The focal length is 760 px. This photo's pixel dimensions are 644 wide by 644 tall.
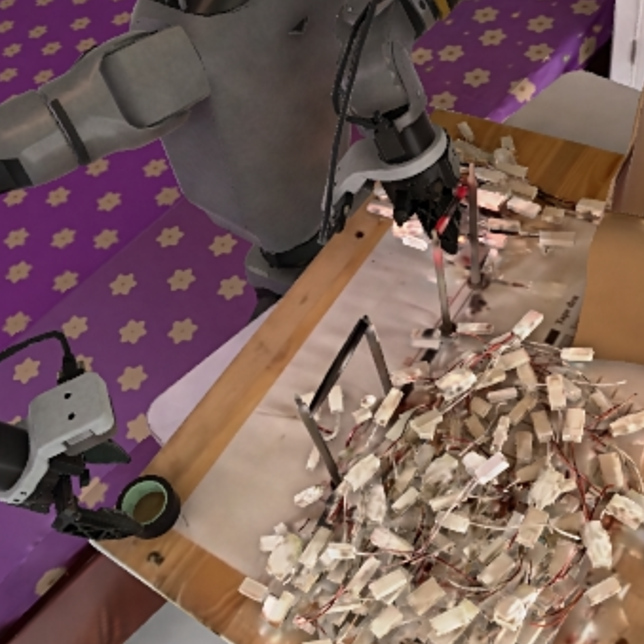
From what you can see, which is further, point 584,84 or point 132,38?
point 584,84

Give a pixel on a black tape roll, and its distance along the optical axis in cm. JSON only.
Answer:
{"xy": [168, 511], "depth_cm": 63.5}

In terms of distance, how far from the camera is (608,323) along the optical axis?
62.1cm

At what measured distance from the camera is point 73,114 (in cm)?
60.3

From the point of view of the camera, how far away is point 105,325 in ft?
4.275

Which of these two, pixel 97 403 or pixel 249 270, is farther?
pixel 249 270

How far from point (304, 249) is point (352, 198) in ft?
0.855

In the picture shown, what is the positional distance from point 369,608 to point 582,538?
0.166m

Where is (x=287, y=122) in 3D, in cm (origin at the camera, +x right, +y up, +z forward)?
(-3.1, 18.0, 71.7)

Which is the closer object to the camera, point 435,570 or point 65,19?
point 435,570

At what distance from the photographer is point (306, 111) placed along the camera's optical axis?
72.9 centimetres

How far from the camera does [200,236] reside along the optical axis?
1383 mm

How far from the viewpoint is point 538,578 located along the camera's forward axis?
550mm

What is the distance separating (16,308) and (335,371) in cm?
99.8

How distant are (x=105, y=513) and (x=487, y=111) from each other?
109.9 centimetres

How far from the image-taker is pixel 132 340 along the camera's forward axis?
4.164 feet

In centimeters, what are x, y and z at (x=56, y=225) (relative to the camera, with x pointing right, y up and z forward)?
(-50.9, 18.2, 148.9)

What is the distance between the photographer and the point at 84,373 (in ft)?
1.831
